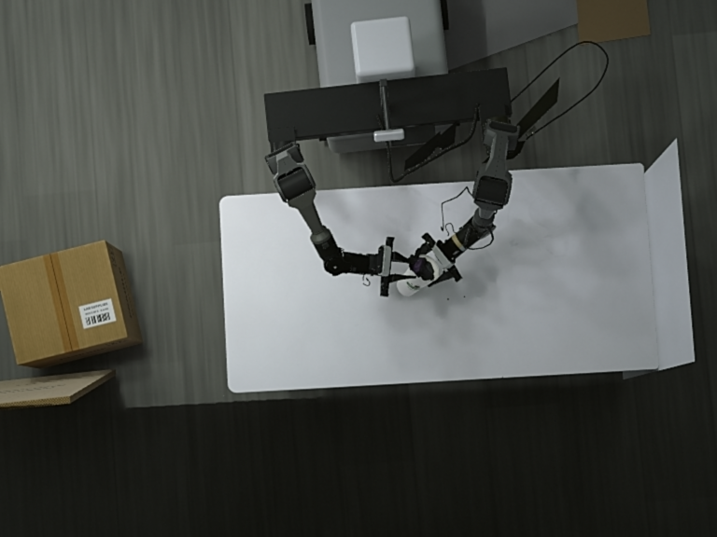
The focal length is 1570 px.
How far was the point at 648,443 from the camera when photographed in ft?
16.894

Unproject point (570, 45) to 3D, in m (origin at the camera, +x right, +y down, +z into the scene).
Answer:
(0.717, -0.755, 5.298)

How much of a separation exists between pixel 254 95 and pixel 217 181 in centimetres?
31.9

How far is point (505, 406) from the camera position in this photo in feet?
16.982

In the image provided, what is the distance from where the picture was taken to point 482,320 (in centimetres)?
446.9

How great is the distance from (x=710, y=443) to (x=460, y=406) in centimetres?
82.7

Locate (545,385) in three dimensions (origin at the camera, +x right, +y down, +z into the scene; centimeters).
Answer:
(61.8, 38.7, 517.9)

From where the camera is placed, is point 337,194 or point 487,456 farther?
point 487,456

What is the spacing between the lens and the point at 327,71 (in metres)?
4.988

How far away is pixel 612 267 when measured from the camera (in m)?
4.473

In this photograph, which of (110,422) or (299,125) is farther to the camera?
(110,422)

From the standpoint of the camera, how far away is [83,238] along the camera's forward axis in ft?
17.318

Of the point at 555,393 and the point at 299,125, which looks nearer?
the point at 299,125

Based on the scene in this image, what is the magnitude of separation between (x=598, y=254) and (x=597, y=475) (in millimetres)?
986

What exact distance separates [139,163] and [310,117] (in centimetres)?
99.1

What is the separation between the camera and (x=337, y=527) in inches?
202.79

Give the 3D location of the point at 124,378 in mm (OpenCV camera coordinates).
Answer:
(-779, 365, 5224)

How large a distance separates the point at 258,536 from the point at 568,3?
2.066 meters

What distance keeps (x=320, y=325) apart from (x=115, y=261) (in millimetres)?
917

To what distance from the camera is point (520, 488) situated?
514.6 cm

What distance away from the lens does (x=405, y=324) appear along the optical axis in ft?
14.678
